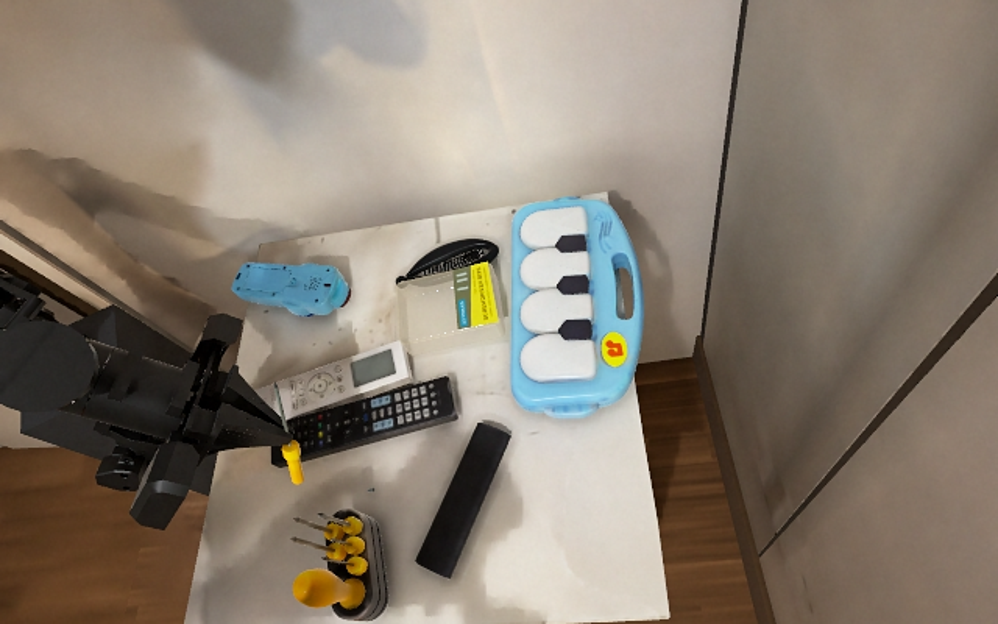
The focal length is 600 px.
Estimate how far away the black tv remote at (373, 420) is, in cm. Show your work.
Physical span ≈ 5.0 cm
Opposite edges: (368, 398), (379, 441)
Span in pixels = √((379 − 368)² + (441 − 398)²) = 44 px
Distance from the camera = focal length × physical span ÷ span in pixels = 600 × 5.0 ÷ 44 = 68.2 cm
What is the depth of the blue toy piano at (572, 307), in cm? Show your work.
Physical span ≈ 14.5 cm
Opposite edges: (511, 307), (644, 307)
Span in pixels = 644 − 511 = 133 px
Distance from the camera = focal length × physical span ÷ span in pixels = 600 × 14.5 ÷ 133 = 65.4 cm
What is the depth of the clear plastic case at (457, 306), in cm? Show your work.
Physical span ≈ 12.5 cm
Opposite edges: (394, 320), (500, 298)
Span in pixels = √((500 − 394)² + (320 − 298)²) = 108 px
Distance from the camera = focal length × physical span ÷ span in pixels = 600 × 12.5 ÷ 108 = 69.4 cm
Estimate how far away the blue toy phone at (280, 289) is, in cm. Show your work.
Physical span ≈ 15.6 cm
Opposite edges: (232, 288), (350, 291)
Span in pixels = √((350 − 232)² + (291 − 288)²) = 118 px
Distance from the camera = focal length × physical span ÷ span in pixels = 600 × 15.6 ÷ 118 = 79.3 cm
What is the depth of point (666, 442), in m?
1.305
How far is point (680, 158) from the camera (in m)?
0.804
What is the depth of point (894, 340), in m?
0.407
